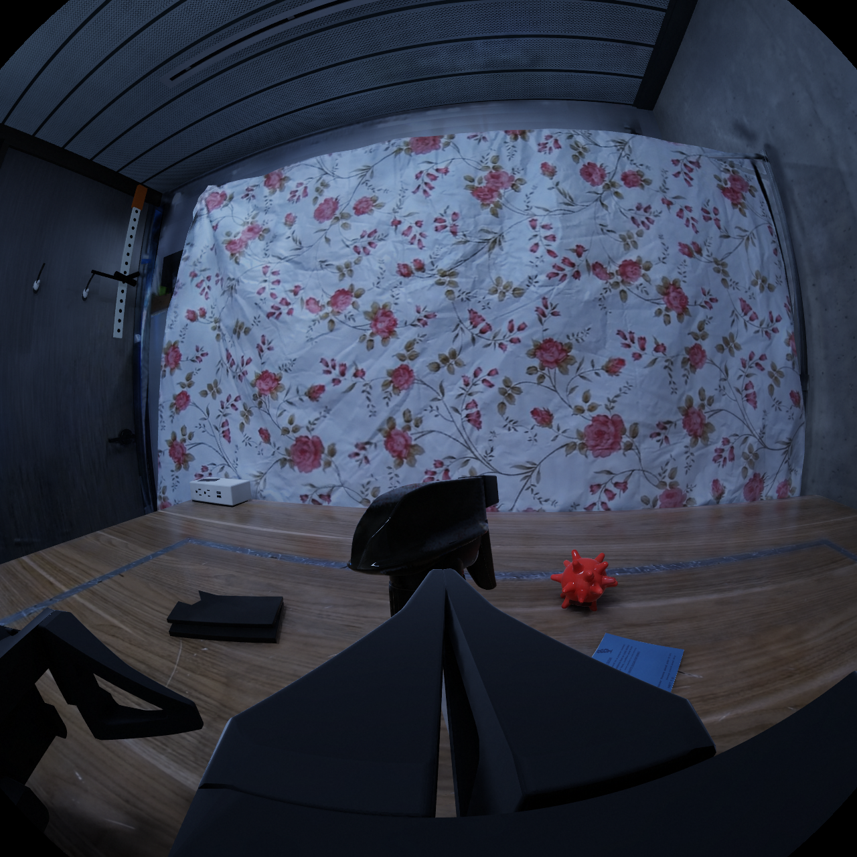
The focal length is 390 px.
| approach-axis distance from the jaw tips to pixel column 733, row 639 | 0.10 m |
| approach-axis distance from the jaw tips to the black spray cap at column 450, row 509 | 0.06 m |
| approach-axis distance from the jaw tips to the black holder at column 202, row 616 | 0.17 m |
| approach-axis distance from the jaw tips to the red spiky ball at column 593, row 579 | 0.21 m |
| approach-axis distance from the jaw tips to pixel column 685, row 618 | 0.16 m |
| approach-axis distance from the jaw tips to pixel column 620, row 573 | 0.28 m |
